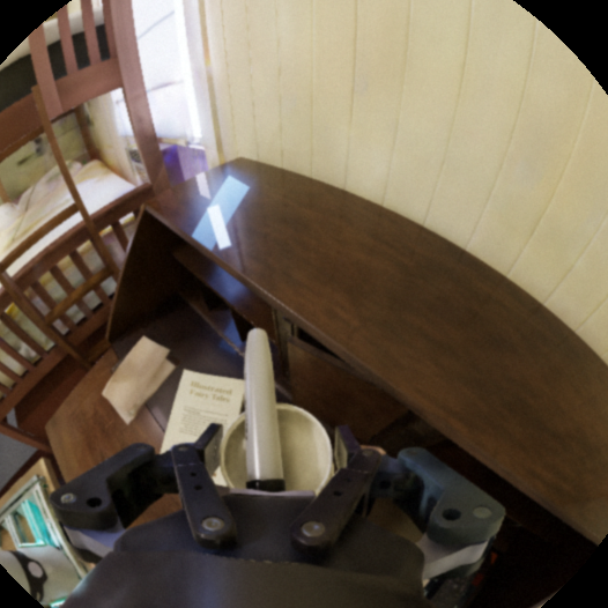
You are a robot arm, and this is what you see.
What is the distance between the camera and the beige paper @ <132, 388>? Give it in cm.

45.2 centimetres

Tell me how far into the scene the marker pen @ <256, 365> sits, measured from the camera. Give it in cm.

13.5 centimetres

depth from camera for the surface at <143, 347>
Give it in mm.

511 millimetres

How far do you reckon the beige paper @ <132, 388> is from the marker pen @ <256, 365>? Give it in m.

0.482 metres

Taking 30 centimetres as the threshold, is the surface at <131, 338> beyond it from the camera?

yes

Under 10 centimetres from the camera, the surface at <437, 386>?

no

